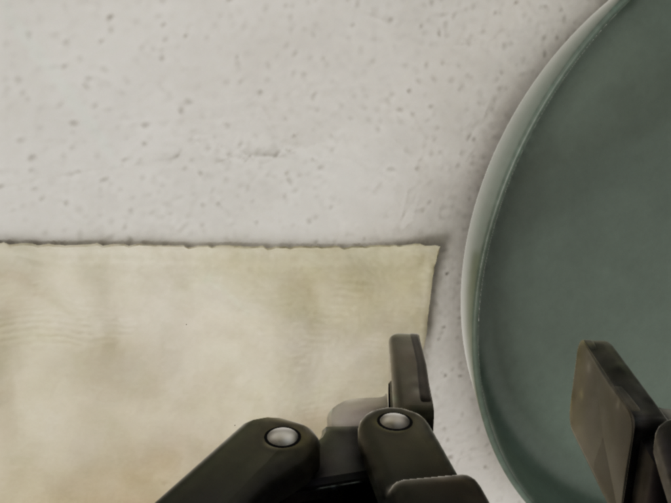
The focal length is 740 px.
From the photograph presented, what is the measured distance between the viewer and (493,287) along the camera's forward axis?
26.4 centimetres

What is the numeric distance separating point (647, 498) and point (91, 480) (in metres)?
0.180

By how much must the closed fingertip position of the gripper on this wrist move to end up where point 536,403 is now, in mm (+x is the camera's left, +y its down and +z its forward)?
(-42, 31, 118)

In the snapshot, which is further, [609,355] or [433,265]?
[433,265]

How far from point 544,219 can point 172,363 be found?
138 mm

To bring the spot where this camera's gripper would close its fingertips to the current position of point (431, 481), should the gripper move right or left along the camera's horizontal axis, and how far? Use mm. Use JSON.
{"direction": "left", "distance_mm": 24}

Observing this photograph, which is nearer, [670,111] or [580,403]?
[580,403]

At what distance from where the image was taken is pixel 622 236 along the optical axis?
0.276 meters

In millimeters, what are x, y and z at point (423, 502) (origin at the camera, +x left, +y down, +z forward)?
(-11, 32, 94)

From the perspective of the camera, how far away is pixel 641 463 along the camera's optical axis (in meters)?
0.128

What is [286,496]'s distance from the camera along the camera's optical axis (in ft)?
0.362

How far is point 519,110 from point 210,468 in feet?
0.550

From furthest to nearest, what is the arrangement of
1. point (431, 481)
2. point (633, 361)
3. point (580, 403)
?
point (633, 361), point (580, 403), point (431, 481)

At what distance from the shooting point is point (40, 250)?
0.705 feet

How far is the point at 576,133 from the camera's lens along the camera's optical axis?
257 millimetres

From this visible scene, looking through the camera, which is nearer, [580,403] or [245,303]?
[580,403]

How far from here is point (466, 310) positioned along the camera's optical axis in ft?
0.796

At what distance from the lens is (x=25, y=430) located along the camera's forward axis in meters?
0.230

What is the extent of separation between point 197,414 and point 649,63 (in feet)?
0.645

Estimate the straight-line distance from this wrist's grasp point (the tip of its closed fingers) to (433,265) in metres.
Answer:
0.090

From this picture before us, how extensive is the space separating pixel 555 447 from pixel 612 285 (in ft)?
0.227

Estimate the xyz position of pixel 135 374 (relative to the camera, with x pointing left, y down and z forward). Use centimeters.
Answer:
(6.3, 3.9, 23.5)

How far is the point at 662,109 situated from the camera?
0.265m

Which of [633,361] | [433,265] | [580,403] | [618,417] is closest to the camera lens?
[618,417]

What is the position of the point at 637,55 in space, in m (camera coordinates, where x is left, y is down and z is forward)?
(-0.104, -0.068, 0.255)

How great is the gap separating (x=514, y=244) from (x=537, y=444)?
0.281 feet

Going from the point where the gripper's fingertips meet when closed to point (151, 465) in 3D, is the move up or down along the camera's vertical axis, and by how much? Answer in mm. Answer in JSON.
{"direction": "down", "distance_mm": 44}
